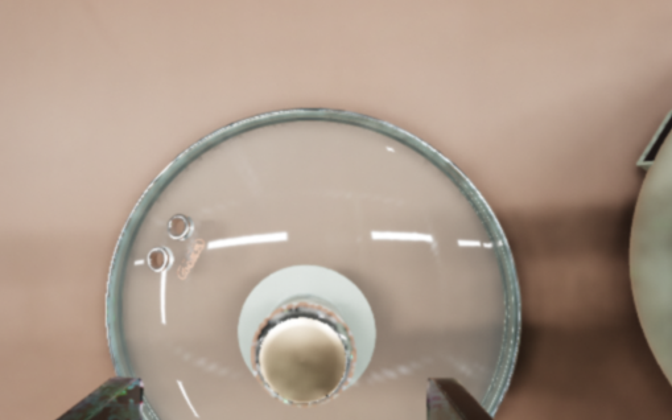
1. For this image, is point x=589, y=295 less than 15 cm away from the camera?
No.
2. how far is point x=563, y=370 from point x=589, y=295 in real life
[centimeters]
4.7
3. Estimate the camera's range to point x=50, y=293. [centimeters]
20.8
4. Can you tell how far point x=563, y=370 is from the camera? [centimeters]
22.0
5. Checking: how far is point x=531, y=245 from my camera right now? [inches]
8.6
